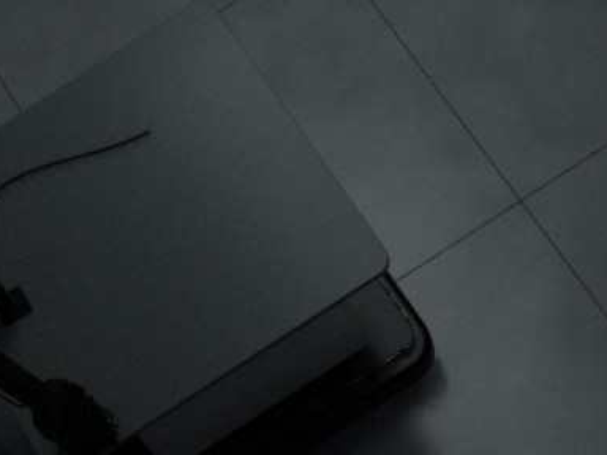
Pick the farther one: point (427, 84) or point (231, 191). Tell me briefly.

Between point (427, 84) and point (231, 191), the more distant from the lens is point (427, 84).

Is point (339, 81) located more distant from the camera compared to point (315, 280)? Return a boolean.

true

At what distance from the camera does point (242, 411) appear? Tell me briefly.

From the lens, point (242, 411) is about 4.64 metres away.

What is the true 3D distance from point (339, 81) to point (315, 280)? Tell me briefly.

The direct distance between point (339, 81) and point (315, 280) works out to 1.10 metres.

